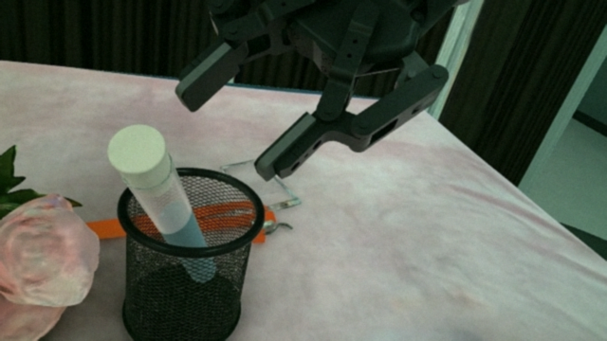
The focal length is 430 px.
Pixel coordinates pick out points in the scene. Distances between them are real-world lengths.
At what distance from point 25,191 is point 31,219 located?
0.077 meters

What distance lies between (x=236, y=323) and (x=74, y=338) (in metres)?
0.106

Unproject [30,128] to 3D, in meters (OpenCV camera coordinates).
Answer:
(-0.309, -0.048, 0.488)

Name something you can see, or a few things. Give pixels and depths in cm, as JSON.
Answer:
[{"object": "black mesh pen holder", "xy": [137, 328], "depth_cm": 28.3}, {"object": "blue-grey tube", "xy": [174, 206], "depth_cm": 19.1}]

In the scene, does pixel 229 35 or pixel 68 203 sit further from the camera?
pixel 68 203

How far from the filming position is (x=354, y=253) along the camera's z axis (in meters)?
0.417

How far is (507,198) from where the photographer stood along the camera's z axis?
0.585 meters

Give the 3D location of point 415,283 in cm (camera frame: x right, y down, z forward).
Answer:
(10.4, 10.5, 39.7)

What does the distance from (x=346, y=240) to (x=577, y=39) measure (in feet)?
3.344

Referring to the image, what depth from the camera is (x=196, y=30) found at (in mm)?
955

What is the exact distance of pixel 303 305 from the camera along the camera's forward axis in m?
0.347

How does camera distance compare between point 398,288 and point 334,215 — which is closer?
point 398,288

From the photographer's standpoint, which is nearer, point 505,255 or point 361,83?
point 505,255

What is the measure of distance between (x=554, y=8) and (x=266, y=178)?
3.556 ft

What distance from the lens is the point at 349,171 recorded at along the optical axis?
55.6 cm

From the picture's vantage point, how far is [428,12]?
23.1cm

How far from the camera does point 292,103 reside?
0.706 metres

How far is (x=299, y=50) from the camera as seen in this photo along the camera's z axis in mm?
249
